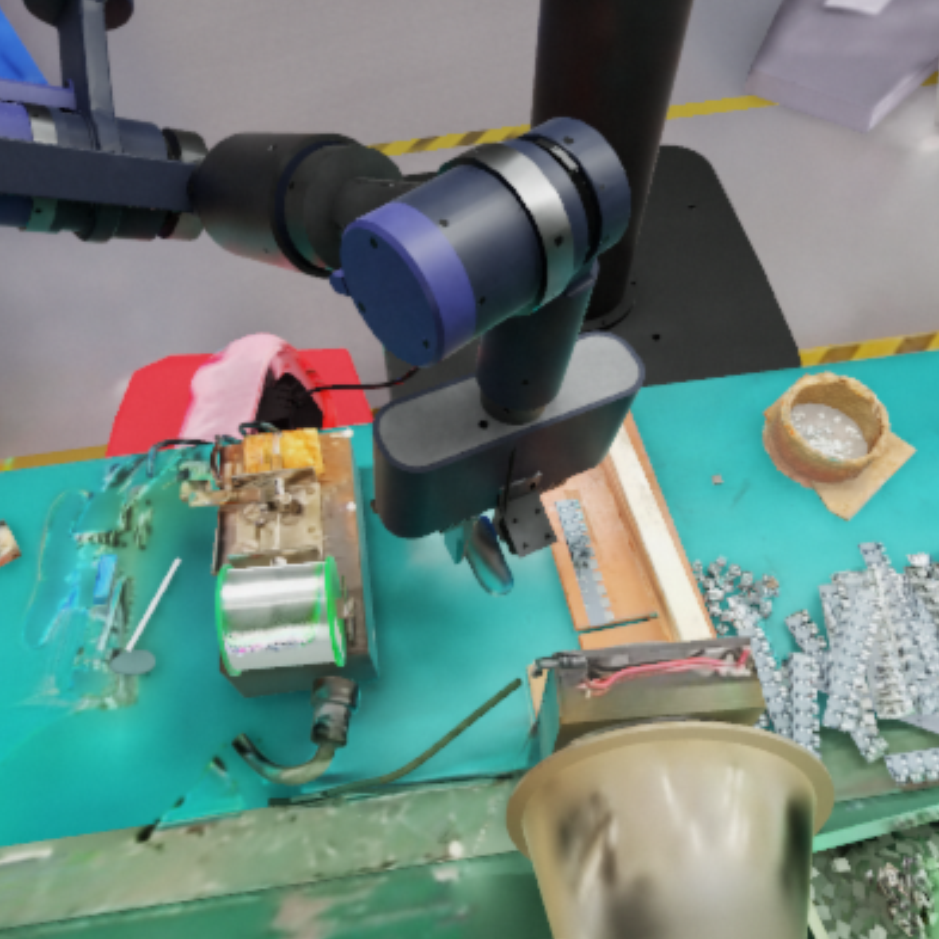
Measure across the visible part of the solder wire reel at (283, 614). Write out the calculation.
Actual size ≈ 7.1 cm
Edges: (217, 621), (336, 610)
Apparent size = √((336 - 217)² + (621 - 610)²) = 120 px
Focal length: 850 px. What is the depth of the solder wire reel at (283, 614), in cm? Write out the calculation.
Depth = focal length × actual size / apparent size = 850 × 7.1 / 120 = 50.3 cm
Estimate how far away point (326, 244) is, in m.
0.41
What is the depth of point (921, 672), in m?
0.59
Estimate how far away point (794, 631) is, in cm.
62.1
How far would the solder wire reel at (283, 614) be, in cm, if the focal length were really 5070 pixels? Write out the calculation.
Depth = focal length × actual size / apparent size = 5070 × 7.1 / 120 = 300.0 cm
